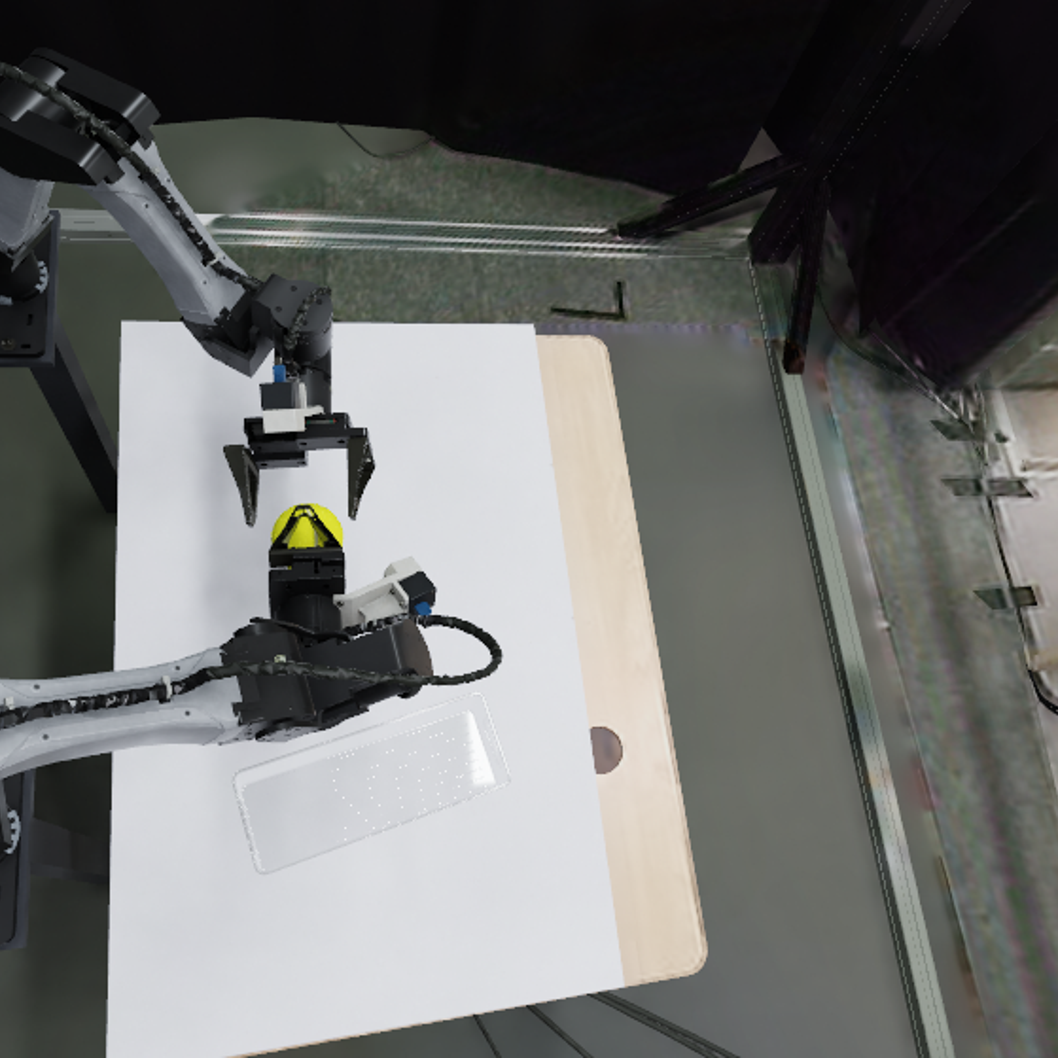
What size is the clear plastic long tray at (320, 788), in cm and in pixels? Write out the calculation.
Real size ≈ 27.4 cm
Edges: (244, 829), (501, 743)
Size in the image = √((501 − 244)² + (829 − 743)²) = 271 px
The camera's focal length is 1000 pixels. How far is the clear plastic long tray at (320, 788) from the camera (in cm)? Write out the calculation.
Distance = focal length × real size ÷ size in the image = 1000 × 27.4 ÷ 271 = 101.1 cm
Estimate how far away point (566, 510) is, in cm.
126.2
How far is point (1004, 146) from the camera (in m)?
1.85
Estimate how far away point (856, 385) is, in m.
2.28
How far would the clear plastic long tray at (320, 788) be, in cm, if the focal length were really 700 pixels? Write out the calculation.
Distance = focal length × real size ÷ size in the image = 700 × 27.4 ÷ 271 = 70.8 cm
